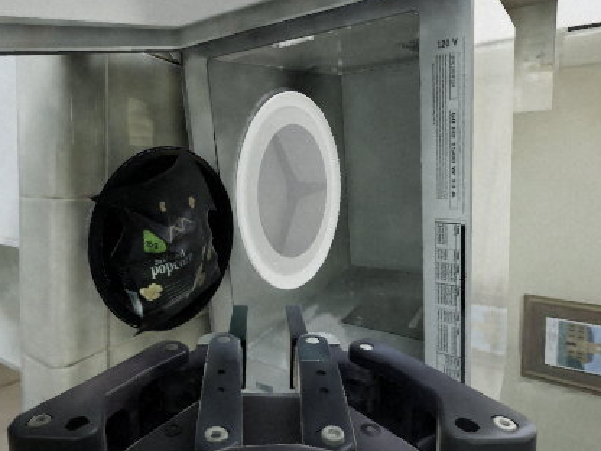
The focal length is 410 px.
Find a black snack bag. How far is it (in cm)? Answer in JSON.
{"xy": [156, 217], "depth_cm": 35.5}
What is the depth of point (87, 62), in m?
0.375
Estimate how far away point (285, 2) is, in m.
0.309
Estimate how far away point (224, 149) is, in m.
0.460
